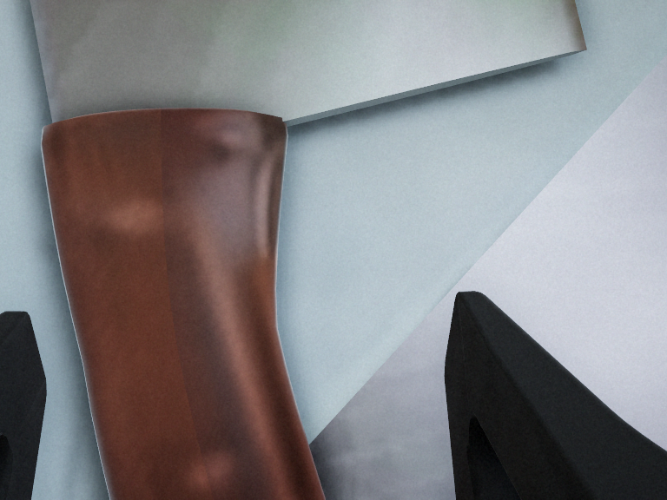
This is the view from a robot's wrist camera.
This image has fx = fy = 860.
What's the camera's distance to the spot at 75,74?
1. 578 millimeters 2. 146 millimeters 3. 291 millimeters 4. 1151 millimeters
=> 2
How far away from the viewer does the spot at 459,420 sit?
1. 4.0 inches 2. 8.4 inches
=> 1
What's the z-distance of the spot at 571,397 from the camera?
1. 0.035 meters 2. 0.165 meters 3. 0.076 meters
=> 3
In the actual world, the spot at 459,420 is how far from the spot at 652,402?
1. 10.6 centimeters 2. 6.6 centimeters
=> 2
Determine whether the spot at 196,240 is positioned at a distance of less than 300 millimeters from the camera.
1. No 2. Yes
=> 2
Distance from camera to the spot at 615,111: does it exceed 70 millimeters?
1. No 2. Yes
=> 2
